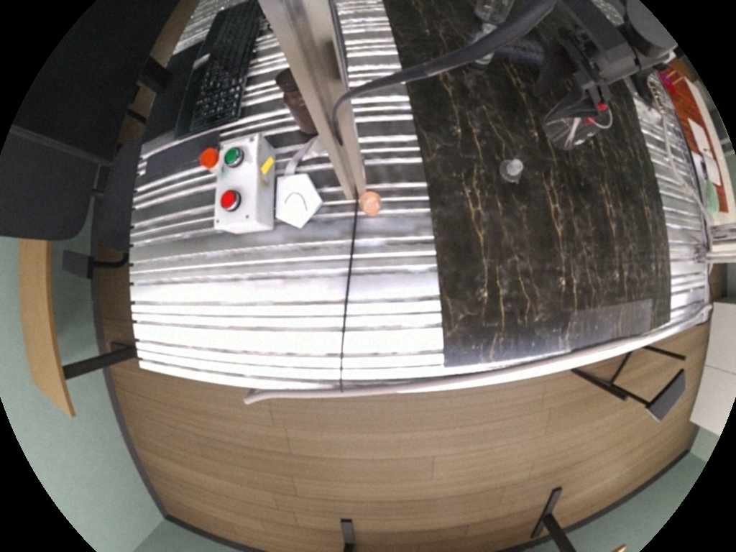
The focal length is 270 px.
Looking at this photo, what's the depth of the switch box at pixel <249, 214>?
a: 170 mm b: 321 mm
b: 321 mm

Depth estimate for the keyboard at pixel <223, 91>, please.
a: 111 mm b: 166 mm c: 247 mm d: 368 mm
d: 368 mm

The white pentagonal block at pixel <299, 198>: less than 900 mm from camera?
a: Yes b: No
a: Yes

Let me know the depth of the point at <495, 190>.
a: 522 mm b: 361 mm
b: 361 mm

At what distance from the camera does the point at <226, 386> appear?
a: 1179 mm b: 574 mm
a: 1179 mm

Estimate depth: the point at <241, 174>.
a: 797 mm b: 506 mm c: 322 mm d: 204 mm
c: 322 mm

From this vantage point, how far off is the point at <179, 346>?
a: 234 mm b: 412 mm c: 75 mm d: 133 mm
b: 412 mm

